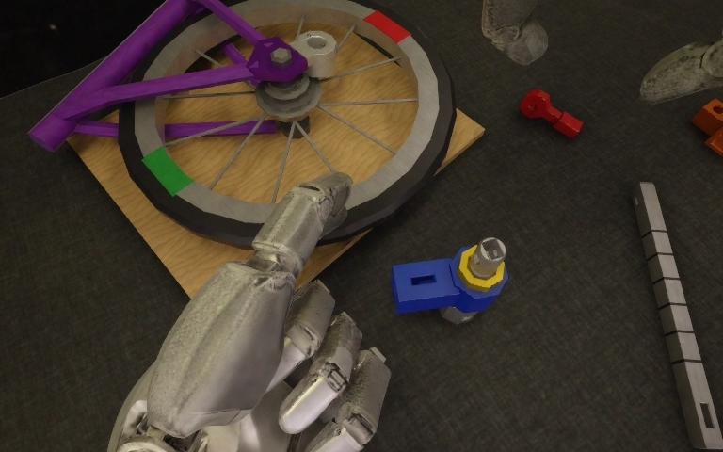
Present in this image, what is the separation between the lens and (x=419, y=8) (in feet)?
1.60

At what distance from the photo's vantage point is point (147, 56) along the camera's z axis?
376mm

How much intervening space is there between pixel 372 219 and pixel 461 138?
0.14 metres

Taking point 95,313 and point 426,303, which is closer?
point 426,303

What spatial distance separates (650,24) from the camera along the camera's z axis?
18.67 inches

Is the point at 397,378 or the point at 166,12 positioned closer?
the point at 397,378

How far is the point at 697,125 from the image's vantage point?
0.41m

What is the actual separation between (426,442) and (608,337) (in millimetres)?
155

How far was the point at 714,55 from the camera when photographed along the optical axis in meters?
0.15

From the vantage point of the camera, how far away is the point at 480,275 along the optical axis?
0.26 meters

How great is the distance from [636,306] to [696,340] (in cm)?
4.4

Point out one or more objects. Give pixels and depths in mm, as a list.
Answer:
- shaft [485,259]: 236 mm
- lever [558,121]: 395 mm
- bushing [484,283]: 253 mm
- bar [681,328]: 307 mm

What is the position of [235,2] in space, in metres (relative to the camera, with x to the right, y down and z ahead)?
(-0.119, -0.211, 0.409)

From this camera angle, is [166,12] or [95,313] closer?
[95,313]

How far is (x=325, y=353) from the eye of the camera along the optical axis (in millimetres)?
190

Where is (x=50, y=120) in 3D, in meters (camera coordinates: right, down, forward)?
(-0.245, -0.083, 0.341)

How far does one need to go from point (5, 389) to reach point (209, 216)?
0.19m

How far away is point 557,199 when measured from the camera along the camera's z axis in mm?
373
